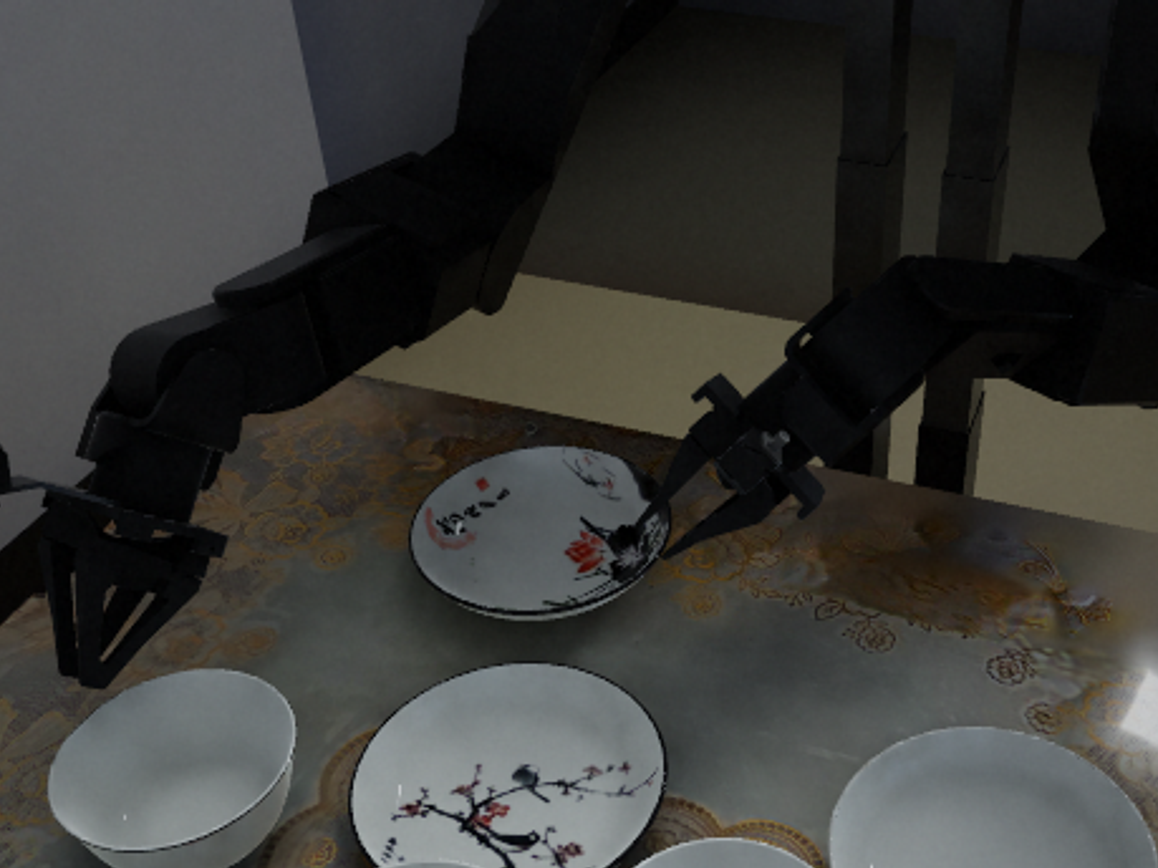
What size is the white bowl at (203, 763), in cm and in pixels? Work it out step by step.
Physical size ≈ 13.2 cm
Opposite edges: (98, 855), (269, 683)
Size in pixels = √((269 − 98)² + (855 − 683)²) = 243 px
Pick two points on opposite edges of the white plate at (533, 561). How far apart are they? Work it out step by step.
Physical size ≈ 18.3 cm
Opposite edges: (409, 533), (671, 533)
Size in pixels = 671 − 409 = 262 px
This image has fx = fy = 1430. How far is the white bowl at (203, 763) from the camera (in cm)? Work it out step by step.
Distance = focal length × physical size ÷ size in pixels = 1430 × 13.2 ÷ 243 = 77.7 cm
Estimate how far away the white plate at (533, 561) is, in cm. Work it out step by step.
Distance = focal length × physical size ÷ size in pixels = 1430 × 18.3 ÷ 262 = 99.9 cm
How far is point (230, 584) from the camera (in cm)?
100.3
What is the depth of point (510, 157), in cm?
109.7
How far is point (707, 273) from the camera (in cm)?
281.2
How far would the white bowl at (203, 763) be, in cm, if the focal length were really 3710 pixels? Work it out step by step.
Distance = focal length × physical size ÷ size in pixels = 3710 × 13.2 ÷ 243 = 201.5 cm
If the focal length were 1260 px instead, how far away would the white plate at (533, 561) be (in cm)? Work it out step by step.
Distance = focal length × physical size ÷ size in pixels = 1260 × 18.3 ÷ 262 = 88.0 cm
